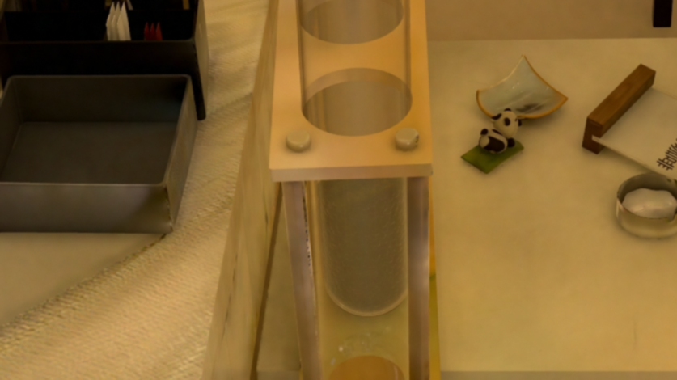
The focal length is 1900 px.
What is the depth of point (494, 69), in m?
2.44
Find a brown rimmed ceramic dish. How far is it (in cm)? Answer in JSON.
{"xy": [524, 78], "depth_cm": 238.4}
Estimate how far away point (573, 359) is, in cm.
202.2
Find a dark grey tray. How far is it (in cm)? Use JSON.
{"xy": [99, 170], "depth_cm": 193.0}
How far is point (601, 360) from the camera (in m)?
2.02
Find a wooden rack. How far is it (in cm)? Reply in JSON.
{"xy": [366, 80], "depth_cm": 165.8}
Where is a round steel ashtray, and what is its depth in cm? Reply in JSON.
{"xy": [645, 208], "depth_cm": 220.2}
